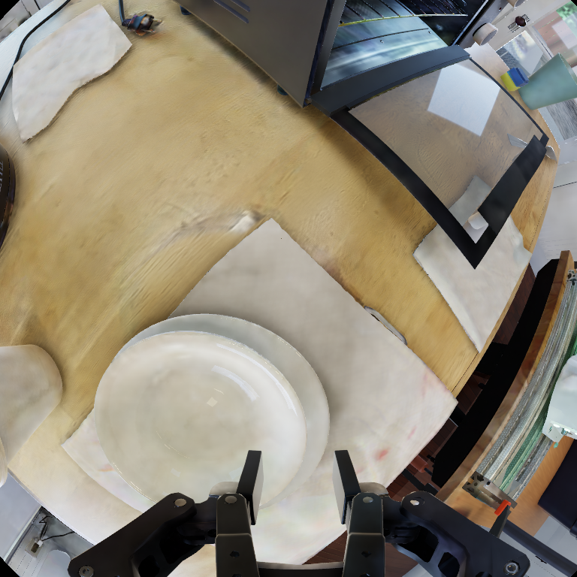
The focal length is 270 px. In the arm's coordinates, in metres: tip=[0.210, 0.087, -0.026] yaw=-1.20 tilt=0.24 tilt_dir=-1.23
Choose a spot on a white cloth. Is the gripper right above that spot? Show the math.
White cloth: pixel (86, 64)
Going straight down, the gripper lands at: (283, 431)
Offset right in the picture: about -0.193 m
Offset up in the picture: about 0.312 m
Picture right, in the arm's axes = (cos(yaw), sin(yaw)) = (cos(-1.20), sin(-1.20)) = (0.362, -0.932)
Picture up, in the arm's axes = (-sin(yaw), cos(yaw)) = (0.932, 0.362)
Move = offset right * picture right + offset up * picture up = -0.193 * (0.362, -0.932) + 0.312 * (0.932, 0.362) = (0.221, 0.293) m
Target = tip + move = (0.210, 0.087) + (0.221, 0.293) = (0.431, 0.380) m
Distance to move = sqrt(0.221^2 + 0.293^2) = 0.367 m
Lined up (within 0.02 m)? 0.367 >= 0.02, so no
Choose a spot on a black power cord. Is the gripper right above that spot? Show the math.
Black power cord: pixel (131, 24)
Going straight down, the gripper lands at: (283, 431)
Offset right in the picture: about -0.157 m
Offset up in the picture: about 0.364 m
Picture right, in the arm's axes = (cos(yaw), sin(yaw)) = (cos(-1.20), sin(-1.20)) = (0.362, -0.932)
Picture up, in the arm's axes = (-sin(yaw), cos(yaw)) = (0.932, 0.362)
Move = offset right * picture right + offset up * picture up = -0.157 * (0.362, -0.932) + 0.364 * (0.932, 0.362) = (0.282, 0.278) m
Target = tip + move = (0.210, 0.087) + (0.282, 0.278) = (0.492, 0.365) m
Distance to move = sqrt(0.282^2 + 0.278^2) = 0.396 m
Lined up (within 0.02 m)? 0.396 >= 0.02, so no
